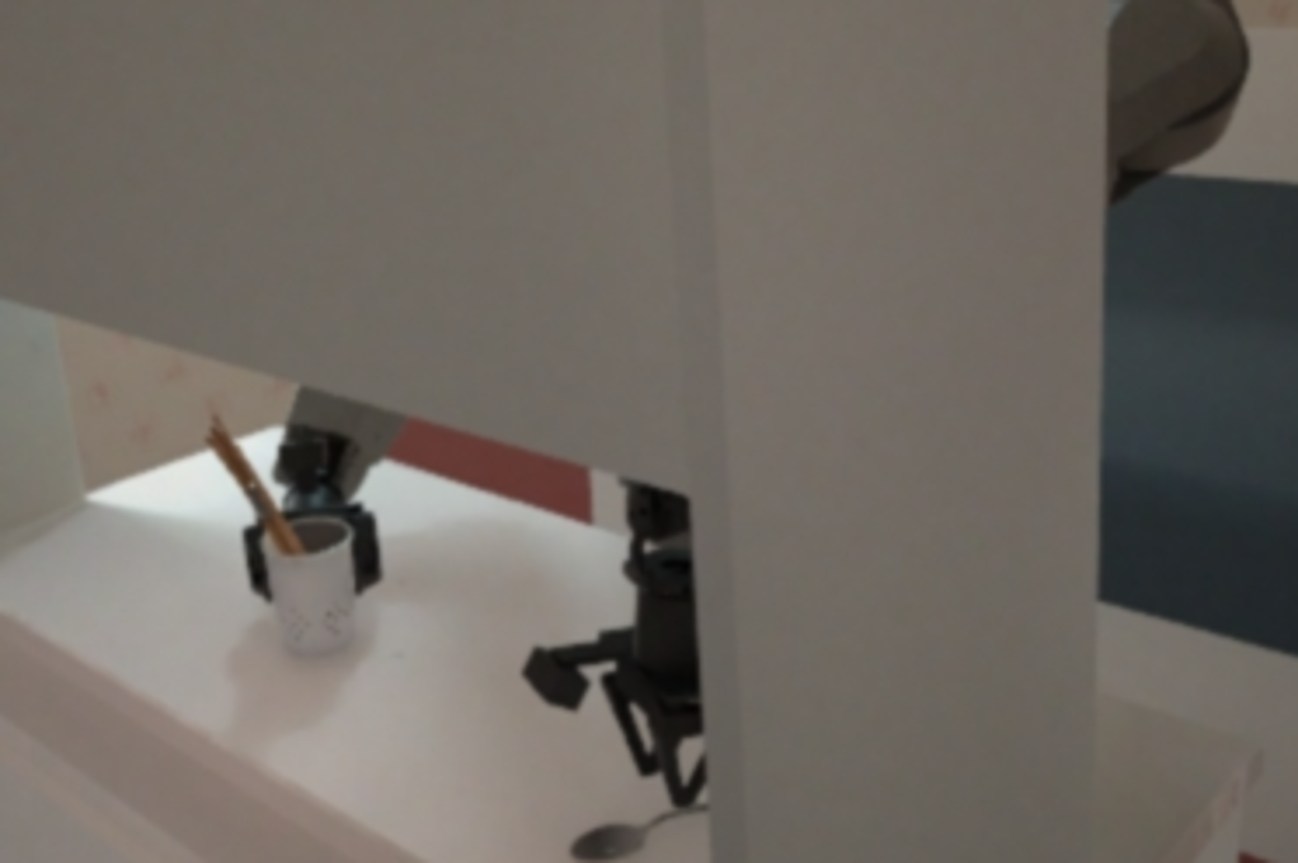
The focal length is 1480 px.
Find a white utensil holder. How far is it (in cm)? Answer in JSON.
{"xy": [307, 600], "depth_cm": 129.0}
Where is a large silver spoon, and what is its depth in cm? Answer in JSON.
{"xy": [589, 843], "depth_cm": 102.2}
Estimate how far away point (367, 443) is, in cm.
151.2
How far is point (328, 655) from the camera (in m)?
1.31
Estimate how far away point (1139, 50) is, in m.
0.97
